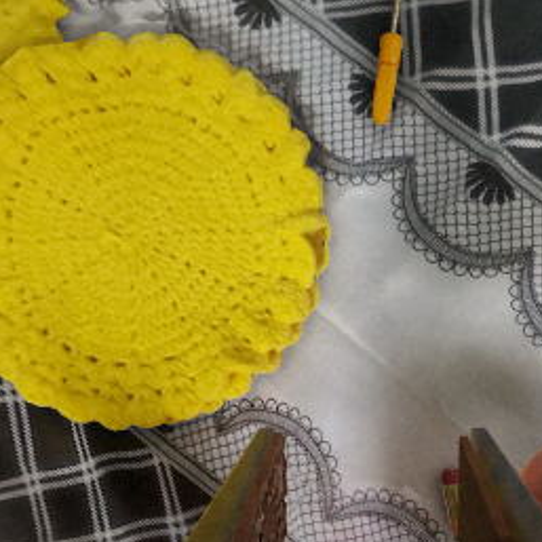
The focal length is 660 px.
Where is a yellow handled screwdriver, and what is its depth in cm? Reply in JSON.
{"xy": [389, 55], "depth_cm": 44.0}
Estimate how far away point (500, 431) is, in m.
0.455
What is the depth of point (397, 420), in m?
0.462
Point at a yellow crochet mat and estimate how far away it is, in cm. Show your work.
Position in the image: (186, 241)
Opposite edges: (97, 31), (173, 423)
Size in pixels = sqrt((173 - 97)^2 + (423 - 31)^2) = 399 px
True size: about 27.9 cm
Distance = focal length * true size / size in pixels = 660 * 27.9 / 399 = 46.2 cm
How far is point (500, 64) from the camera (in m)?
0.447
